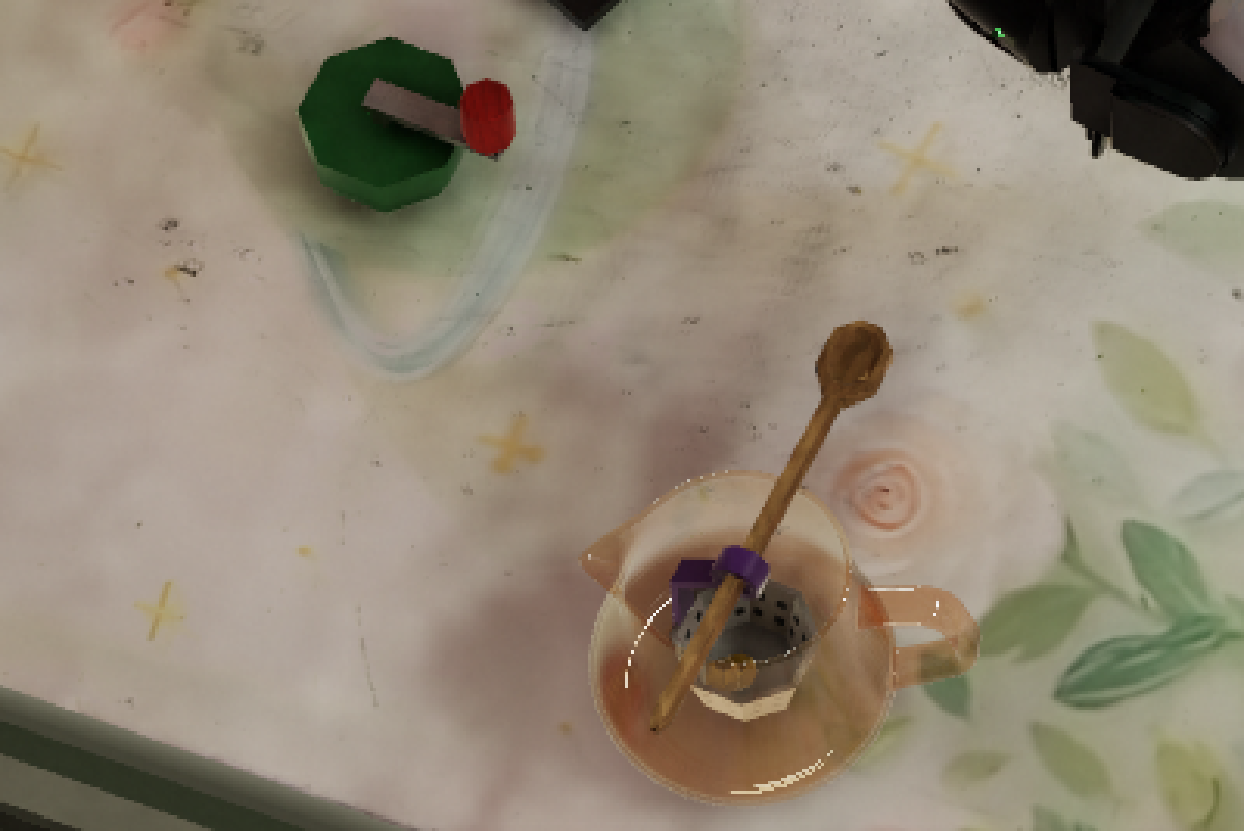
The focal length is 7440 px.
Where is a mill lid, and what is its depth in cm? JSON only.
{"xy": [359, 107], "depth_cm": 266.5}
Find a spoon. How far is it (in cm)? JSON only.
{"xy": [844, 362], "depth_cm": 252.2}
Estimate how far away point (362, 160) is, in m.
2.652
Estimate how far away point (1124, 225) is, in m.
2.649
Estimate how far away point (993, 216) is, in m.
2.655
